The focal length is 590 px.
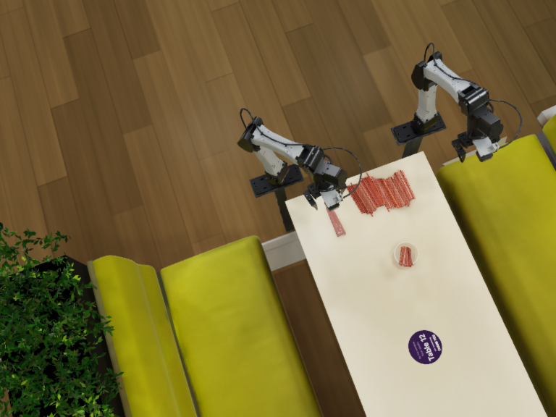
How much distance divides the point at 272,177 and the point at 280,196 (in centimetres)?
29.0

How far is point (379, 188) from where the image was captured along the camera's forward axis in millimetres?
2356

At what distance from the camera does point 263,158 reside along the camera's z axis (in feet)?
7.039

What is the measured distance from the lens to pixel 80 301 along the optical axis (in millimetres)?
2115

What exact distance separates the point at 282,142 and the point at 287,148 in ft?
0.079

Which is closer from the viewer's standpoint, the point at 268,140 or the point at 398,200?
the point at 268,140

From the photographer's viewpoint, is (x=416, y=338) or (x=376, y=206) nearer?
(x=416, y=338)

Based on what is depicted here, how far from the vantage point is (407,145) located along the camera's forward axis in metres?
2.591

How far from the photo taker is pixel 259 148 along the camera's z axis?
6.847ft

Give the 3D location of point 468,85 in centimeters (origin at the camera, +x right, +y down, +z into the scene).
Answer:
(60.7, -39.4, 188.5)

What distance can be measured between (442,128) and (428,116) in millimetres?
194

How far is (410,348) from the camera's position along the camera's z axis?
2.176 m

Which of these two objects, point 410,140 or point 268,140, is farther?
point 410,140

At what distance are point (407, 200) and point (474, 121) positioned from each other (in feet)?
1.642

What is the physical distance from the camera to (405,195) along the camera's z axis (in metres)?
2.338

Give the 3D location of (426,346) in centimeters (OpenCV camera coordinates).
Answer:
(54.8, 50.8, 217.3)

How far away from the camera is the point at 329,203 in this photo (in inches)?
79.89
